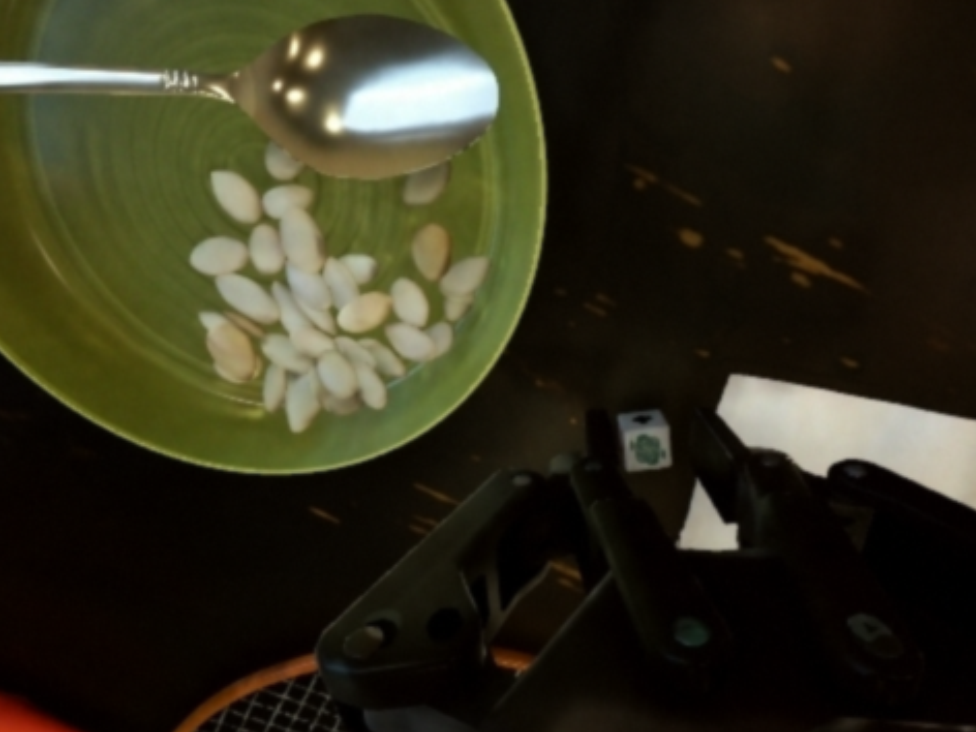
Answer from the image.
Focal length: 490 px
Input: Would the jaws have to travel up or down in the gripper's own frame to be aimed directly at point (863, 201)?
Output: Move up.
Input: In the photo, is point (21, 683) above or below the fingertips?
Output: In the photo, point (21, 683) is below the fingertips.
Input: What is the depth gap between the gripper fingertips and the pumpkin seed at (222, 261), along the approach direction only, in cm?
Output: Approximately 1.1 cm.
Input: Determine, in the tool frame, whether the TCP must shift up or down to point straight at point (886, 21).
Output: You'd move up.
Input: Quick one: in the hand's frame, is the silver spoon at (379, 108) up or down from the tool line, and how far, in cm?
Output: Move the gripper 10.2 cm up.
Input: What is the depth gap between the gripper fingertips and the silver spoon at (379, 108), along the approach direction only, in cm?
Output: Approximately 0.9 cm.
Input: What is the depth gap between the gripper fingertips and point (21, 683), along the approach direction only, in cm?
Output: Approximately 1.8 cm.
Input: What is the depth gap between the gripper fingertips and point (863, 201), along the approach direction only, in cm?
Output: Approximately 1.1 cm.
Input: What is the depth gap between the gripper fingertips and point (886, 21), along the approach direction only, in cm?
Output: Approximately 1.2 cm.
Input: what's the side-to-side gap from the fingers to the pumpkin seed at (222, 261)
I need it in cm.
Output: From here, 14.1 cm to the left.
